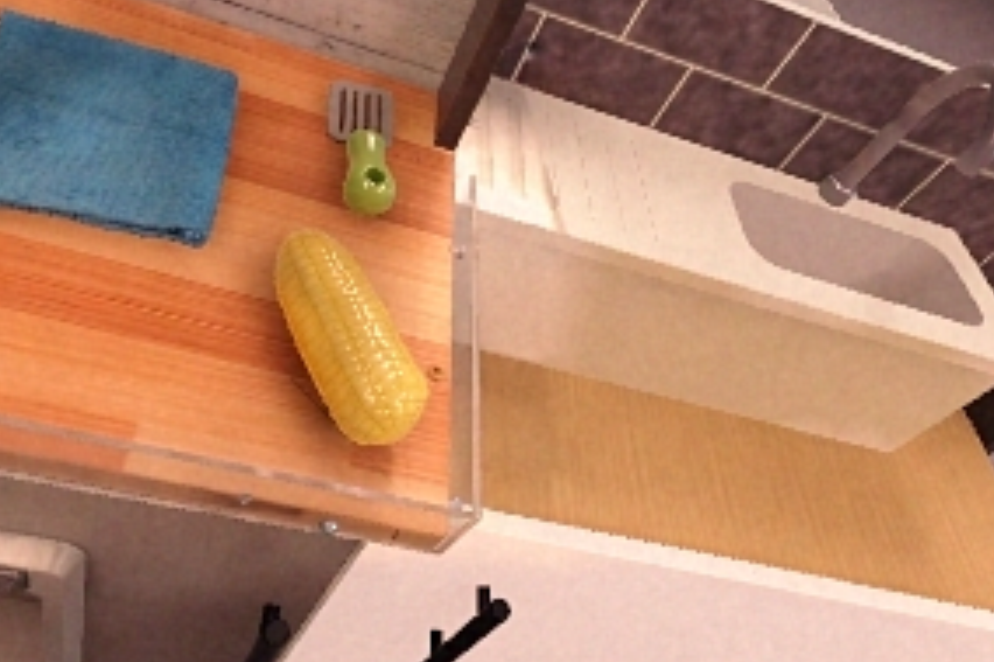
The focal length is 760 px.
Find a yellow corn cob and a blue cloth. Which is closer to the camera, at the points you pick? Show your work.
Yellow corn cob: pixel (386, 408), depth ≈ 24.1 cm
Blue cloth: pixel (155, 166), depth ≈ 30.5 cm
Comparison: 24.1 < 30.5
Closer: yellow corn cob
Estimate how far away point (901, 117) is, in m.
0.45
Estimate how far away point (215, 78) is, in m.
0.35
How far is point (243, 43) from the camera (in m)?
0.39
